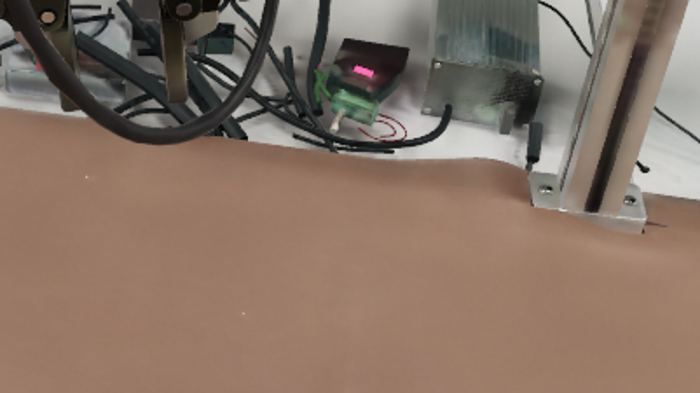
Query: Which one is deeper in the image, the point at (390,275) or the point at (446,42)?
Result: the point at (446,42)
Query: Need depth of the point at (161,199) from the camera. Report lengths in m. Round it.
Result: 1.02 m
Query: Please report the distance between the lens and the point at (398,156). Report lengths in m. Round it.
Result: 1.14 m
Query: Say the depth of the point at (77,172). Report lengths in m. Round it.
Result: 1.03 m
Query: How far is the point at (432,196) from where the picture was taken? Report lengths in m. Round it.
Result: 1.06 m
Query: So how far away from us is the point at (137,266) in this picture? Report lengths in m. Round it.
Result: 0.97 m
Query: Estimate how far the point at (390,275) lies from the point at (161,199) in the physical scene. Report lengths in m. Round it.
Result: 0.16 m
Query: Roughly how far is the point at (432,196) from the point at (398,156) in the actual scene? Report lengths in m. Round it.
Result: 0.08 m
